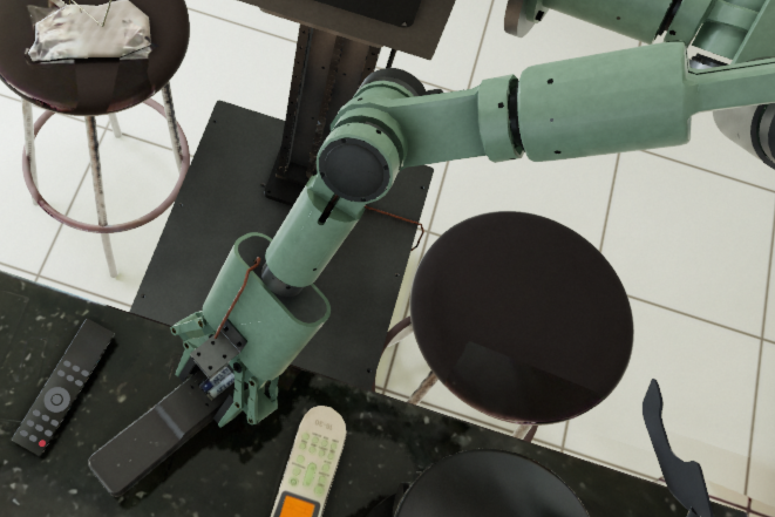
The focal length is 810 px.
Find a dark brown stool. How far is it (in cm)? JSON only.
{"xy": [538, 312], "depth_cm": 138.6}
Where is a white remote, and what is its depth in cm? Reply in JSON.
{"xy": [305, 471], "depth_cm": 82.9}
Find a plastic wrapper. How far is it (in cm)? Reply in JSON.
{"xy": [77, 35], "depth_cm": 148.5}
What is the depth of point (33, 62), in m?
1.485
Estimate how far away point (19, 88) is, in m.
1.480
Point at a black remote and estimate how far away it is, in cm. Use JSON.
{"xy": [130, 443], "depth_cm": 78.9}
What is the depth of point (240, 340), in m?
0.700
